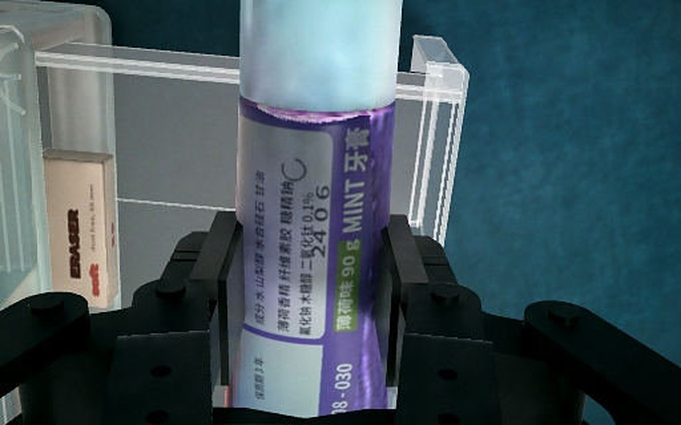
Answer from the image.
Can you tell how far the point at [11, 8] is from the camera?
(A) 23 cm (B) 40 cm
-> A
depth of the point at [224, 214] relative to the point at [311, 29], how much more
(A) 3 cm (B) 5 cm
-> A
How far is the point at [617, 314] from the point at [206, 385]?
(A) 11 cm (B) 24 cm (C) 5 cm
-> B
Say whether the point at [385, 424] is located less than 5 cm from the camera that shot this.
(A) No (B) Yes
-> A
